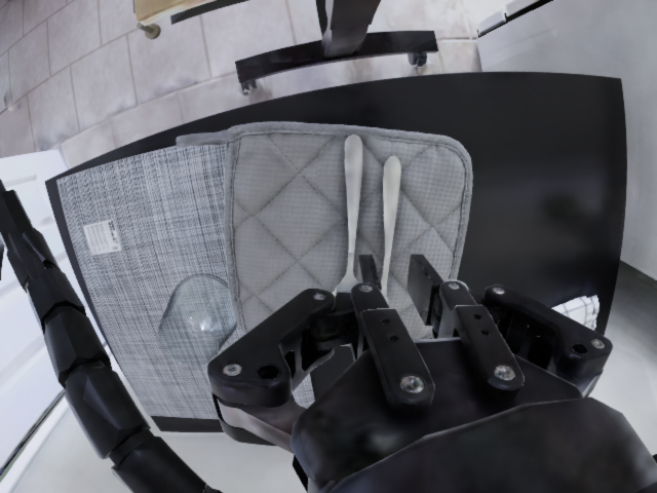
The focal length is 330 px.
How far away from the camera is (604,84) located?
324 mm

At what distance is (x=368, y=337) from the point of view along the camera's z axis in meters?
0.094

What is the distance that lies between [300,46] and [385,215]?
2.673 feet

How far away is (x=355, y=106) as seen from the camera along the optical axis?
0.344 m

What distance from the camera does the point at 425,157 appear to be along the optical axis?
248mm

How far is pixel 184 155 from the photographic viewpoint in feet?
1.158

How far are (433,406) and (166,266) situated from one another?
41.0cm

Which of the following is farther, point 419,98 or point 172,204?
point 172,204

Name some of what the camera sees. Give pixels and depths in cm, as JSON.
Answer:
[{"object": "clear stemless glass", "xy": [200, 306], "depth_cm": 32.2}]

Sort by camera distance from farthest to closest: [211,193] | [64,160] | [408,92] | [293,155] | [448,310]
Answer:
[64,160], [211,193], [408,92], [293,155], [448,310]

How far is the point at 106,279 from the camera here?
0.406 metres

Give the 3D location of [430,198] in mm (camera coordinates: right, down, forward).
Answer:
(84, -39, 258)

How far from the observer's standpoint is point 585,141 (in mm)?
354

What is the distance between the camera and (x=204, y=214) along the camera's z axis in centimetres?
38.0

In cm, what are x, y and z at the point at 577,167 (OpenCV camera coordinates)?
(35.8, -11.3, 36.7)

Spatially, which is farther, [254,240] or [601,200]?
[601,200]

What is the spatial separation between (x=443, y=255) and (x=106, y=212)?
1.375 feet

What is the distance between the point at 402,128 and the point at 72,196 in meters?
0.454
